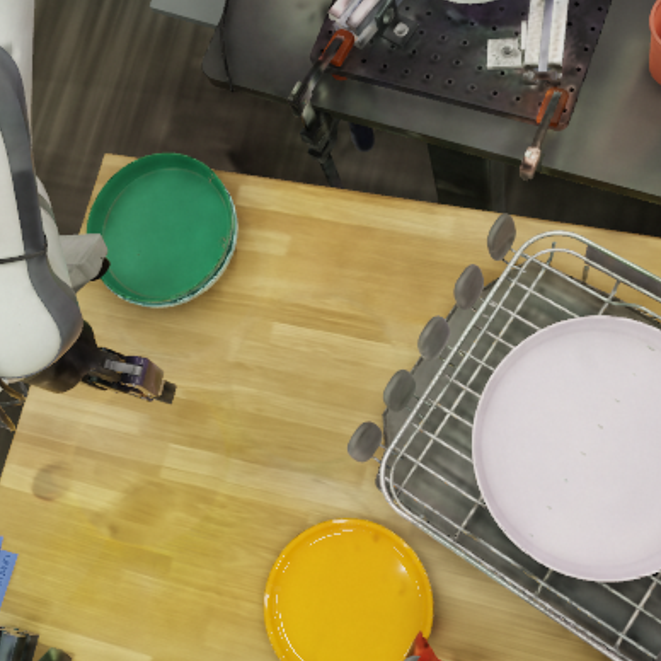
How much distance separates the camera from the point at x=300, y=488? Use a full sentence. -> Seen from the camera, the point at x=300, y=488 lies at a depth of 95.0 cm.
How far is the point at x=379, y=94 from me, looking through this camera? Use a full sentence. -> Relative to the camera, the point at x=379, y=94 sits at a depth of 100.8 cm.
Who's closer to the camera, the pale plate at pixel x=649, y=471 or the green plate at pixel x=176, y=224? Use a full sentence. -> In the comparison between the pale plate at pixel x=649, y=471 and the green plate at pixel x=176, y=224, the closer to the camera is the pale plate.
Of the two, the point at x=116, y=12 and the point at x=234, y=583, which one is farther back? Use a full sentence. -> From the camera's viewpoint, the farther of the point at x=116, y=12 and the point at x=234, y=583 is the point at x=116, y=12.
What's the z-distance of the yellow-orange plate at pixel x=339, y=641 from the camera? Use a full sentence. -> The depth of the yellow-orange plate at pixel x=339, y=641 is 89.4 cm.
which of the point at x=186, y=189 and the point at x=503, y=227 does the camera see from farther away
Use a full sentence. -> Of the point at x=186, y=189 and the point at x=503, y=227, the camera is farther from the point at x=186, y=189.
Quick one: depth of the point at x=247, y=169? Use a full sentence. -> Relative to the camera, the point at x=247, y=169 sits at a depth of 189.7 cm.
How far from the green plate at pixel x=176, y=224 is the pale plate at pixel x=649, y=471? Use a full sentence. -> Measured point to point, the pale plate at pixel x=649, y=471 and the green plate at pixel x=176, y=224 are 59.4 cm apart.
